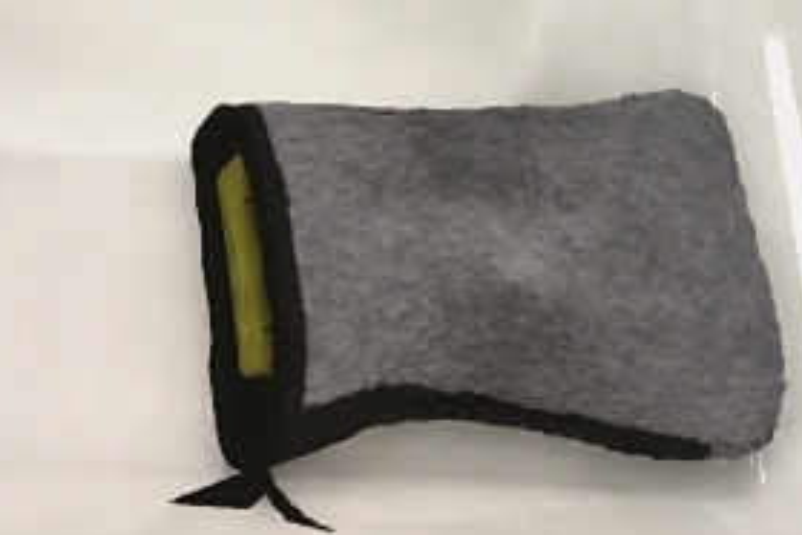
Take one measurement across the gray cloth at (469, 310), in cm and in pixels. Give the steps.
Physical size ≈ 14.8 cm
Edge pixels: (210, 318), (775, 302)
Size in pixels = √((775 − 210)² + (318 − 302)²) = 565 px
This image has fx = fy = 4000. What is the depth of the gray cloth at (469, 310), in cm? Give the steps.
Distance = focal length × physical size / size in pixels = 4000 × 14.8 / 565 = 104.8 cm
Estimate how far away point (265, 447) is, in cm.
95.7
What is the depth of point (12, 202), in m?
0.976
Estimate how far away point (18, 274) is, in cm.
97.0
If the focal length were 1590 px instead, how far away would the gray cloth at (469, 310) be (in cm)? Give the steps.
Distance = focal length × physical size / size in pixels = 1590 × 14.8 / 565 = 41.6 cm
